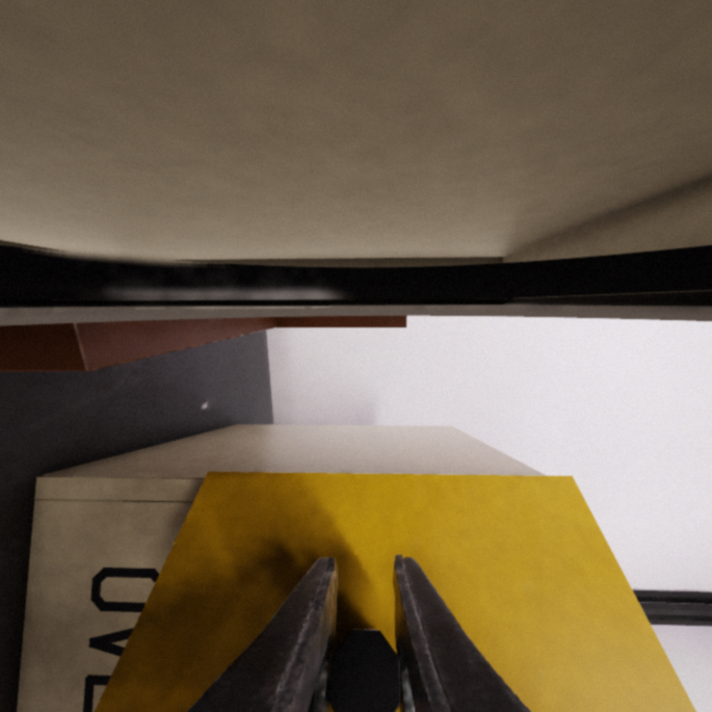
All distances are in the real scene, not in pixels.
the point at column 225, row 372–the point at column 595, row 348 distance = 462 mm
distance camera to the point at column 47, row 439 = 131 mm
the point at column 595, row 348 vs the point at column 79, row 491 depth delta = 218 mm
straight-line distance the point at column 47, row 439 to the point at column 192, row 446 = 66 mm
